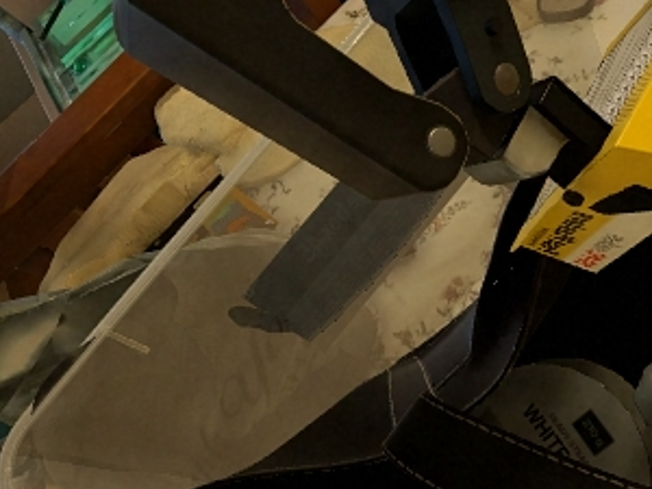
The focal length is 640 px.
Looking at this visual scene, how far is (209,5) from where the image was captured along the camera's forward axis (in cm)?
9.7

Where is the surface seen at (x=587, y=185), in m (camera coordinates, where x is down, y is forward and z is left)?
(-0.012, 0.129, -0.055)

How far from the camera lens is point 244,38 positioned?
99mm

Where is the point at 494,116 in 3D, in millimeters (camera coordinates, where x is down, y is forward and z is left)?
(-24, 118, -32)

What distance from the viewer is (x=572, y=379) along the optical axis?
1.252 feet

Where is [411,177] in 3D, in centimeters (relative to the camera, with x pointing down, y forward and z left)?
(-1.1, 10.6, -1.5)

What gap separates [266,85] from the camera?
100 mm

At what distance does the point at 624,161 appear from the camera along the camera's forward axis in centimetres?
11.1

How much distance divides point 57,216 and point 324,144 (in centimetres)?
78.0

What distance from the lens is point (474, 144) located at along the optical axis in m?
0.117

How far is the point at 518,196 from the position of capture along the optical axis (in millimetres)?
373

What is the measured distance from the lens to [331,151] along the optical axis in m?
0.112

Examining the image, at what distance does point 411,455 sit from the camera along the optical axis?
217 mm
